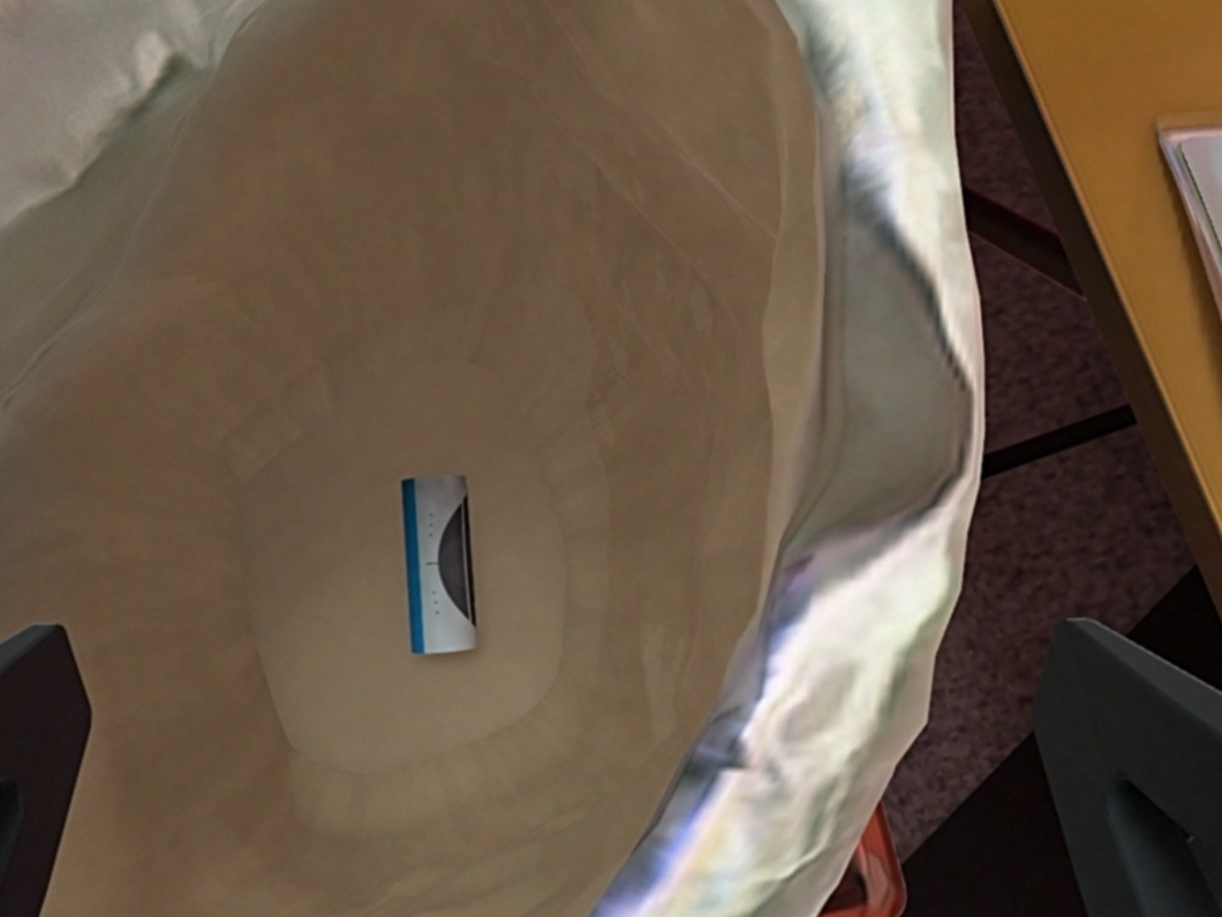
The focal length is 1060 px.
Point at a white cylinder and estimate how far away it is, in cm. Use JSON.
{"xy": [443, 511], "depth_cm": 75.2}
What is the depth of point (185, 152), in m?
0.356
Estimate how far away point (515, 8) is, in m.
0.390
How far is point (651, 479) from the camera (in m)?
0.687
